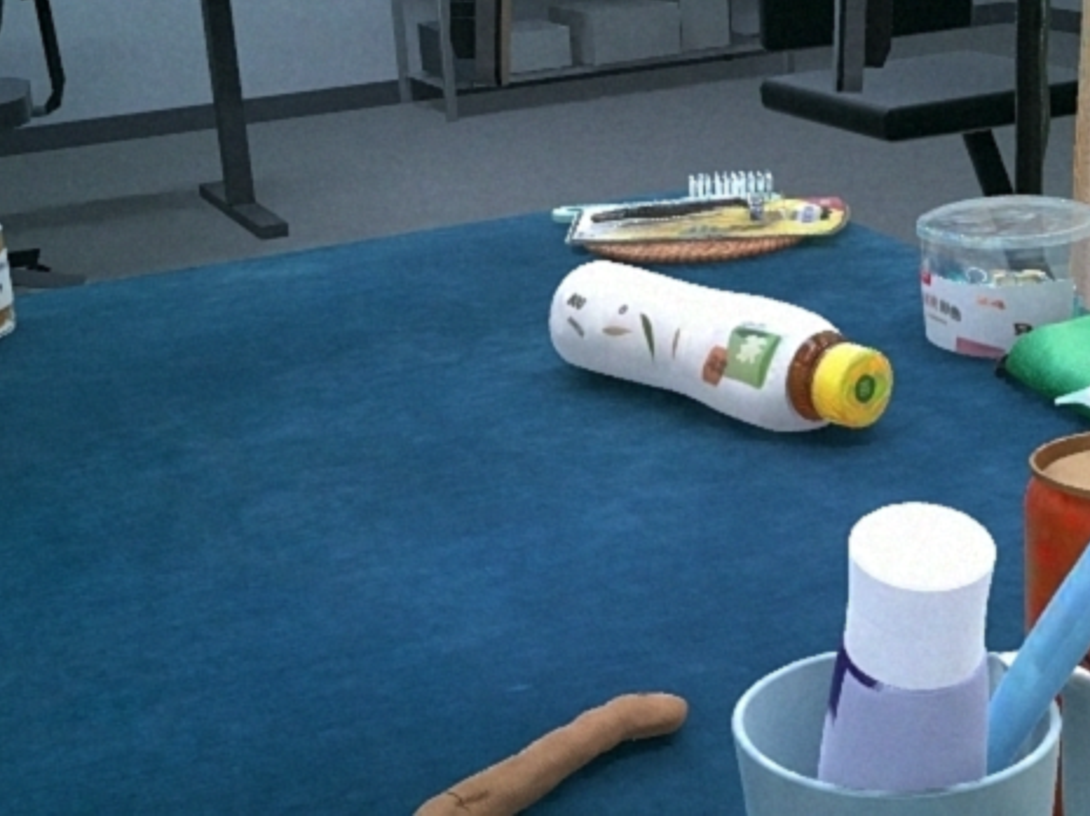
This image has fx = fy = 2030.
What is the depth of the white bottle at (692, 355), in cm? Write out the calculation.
Real span ≈ 5.8 cm
Endpoints: (680, 393), (714, 289)
Span in pixels = √((714 - 680)² + (393 - 289)²) = 109 px
Distance = focal length · real span / span in pixels = 2030 · 5.8 / 109 = 108.0 cm
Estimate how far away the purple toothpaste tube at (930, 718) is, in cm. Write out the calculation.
Real span ≈ 3.7 cm
Endpoints: (827, 709), (988, 724)
Span in pixels = √((988 - 827)² + (724 - 709)²) = 162 px
Distance = focal length · real span / span in pixels = 2030 · 3.7 / 162 = 46.4 cm
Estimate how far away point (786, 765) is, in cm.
53.5
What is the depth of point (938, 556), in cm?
44.6
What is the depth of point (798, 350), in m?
1.00
